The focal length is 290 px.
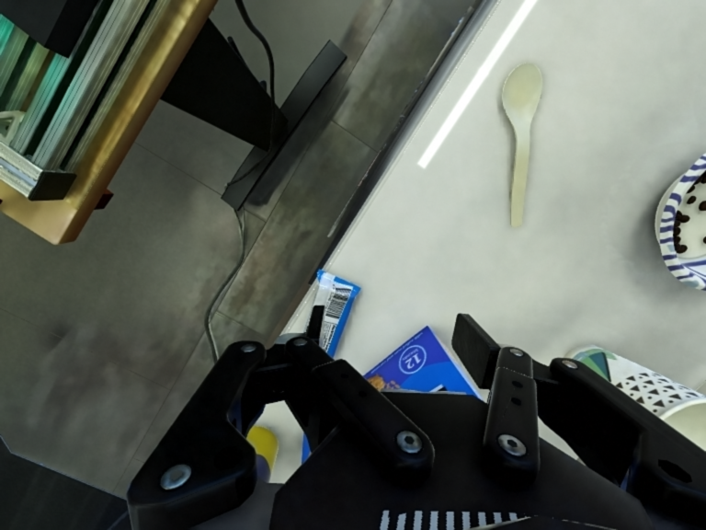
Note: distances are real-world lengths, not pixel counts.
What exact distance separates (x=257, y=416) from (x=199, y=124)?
1224 mm

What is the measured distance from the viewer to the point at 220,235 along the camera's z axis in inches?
45.46

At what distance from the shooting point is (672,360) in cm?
34.9

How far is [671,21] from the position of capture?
0.847ft

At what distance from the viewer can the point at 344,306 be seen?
30.1cm

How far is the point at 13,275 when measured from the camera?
1.176 m

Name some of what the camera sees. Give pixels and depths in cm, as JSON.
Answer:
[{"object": "patterned bowl", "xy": [685, 266], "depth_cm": 29.9}, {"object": "cream spoon", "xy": [522, 100], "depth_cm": 27.0}]

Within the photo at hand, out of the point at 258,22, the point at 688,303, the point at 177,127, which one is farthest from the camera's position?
the point at 177,127

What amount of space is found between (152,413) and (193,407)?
171.4cm

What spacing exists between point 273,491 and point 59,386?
189.4 centimetres

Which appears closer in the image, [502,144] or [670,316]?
[502,144]

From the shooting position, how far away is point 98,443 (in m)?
1.396

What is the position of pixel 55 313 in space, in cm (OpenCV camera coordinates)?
(-127.3, 20.7, 122.2)

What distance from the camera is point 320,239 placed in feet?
3.836

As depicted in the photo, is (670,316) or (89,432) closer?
(670,316)

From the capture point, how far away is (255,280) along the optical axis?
47.49 inches

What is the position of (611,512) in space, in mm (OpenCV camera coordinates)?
(56, 53, 61)

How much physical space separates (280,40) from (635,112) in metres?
1.086
